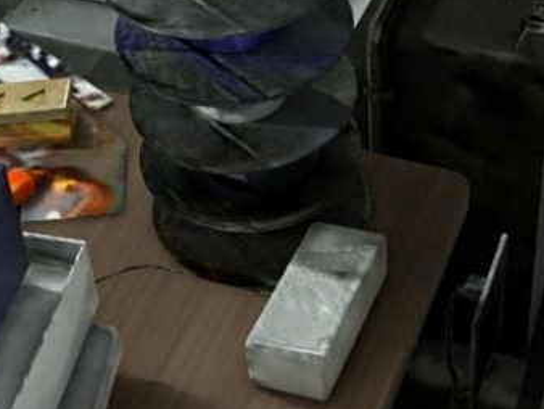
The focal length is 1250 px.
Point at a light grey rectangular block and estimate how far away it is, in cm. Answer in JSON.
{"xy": [327, 311], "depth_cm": 100.3}
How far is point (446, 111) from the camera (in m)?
1.62
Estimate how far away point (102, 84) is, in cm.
247.6
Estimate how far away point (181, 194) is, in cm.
110.1
